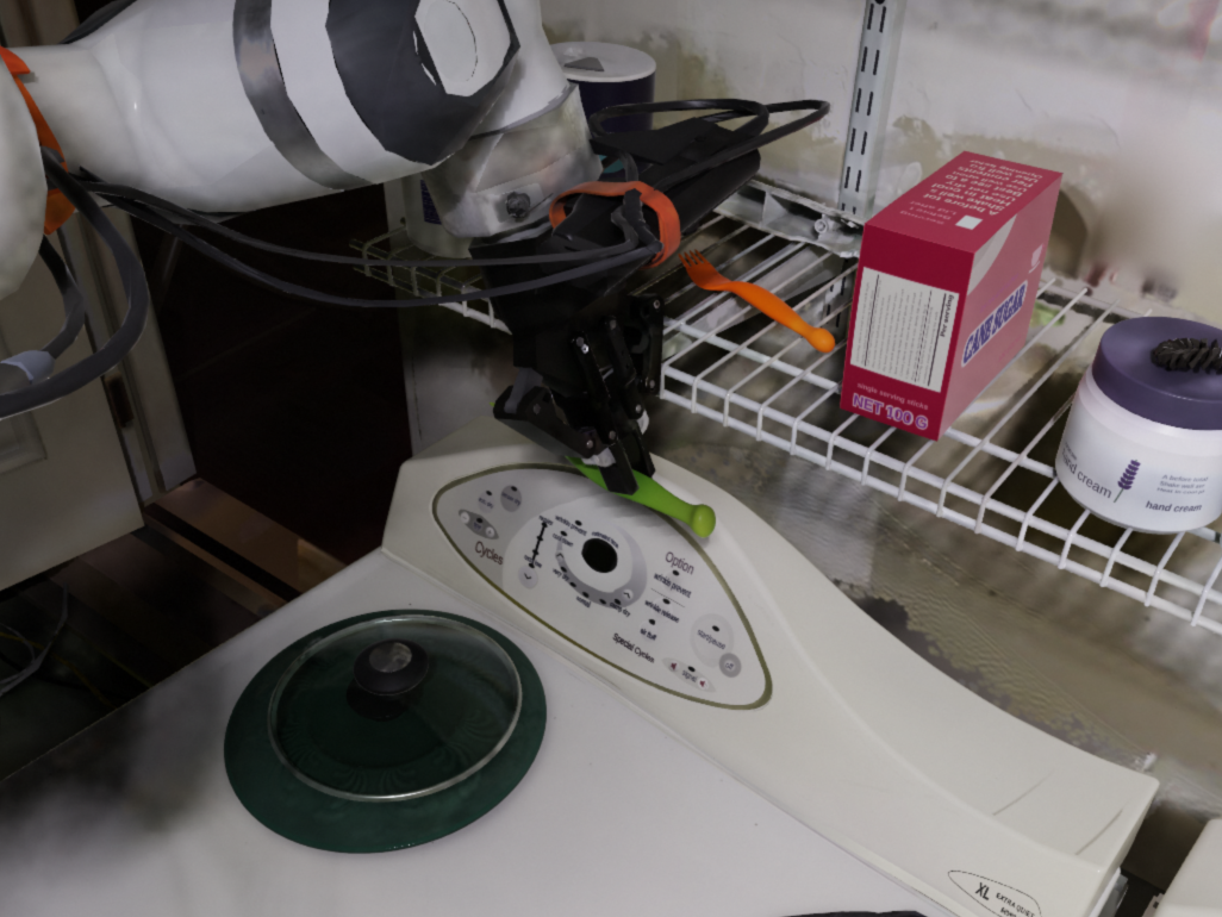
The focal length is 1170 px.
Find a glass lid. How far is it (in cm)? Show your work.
Position in the image: (425, 711)
Opposite edges: (268, 707), (520, 707)
Span in pixels = 520 − 268 = 252 px
Actual span ≈ 18.7 cm
Distance from the camera = focal length × actual span / span in pixels = 1170 × 18.7 / 252 = 86.8 cm
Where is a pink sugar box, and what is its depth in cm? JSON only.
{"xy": [924, 362], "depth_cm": 68.0}
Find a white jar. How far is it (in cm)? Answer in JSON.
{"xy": [1178, 492], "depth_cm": 62.7}
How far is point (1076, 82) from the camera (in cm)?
84.2
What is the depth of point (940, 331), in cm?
66.5
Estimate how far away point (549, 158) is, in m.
0.565
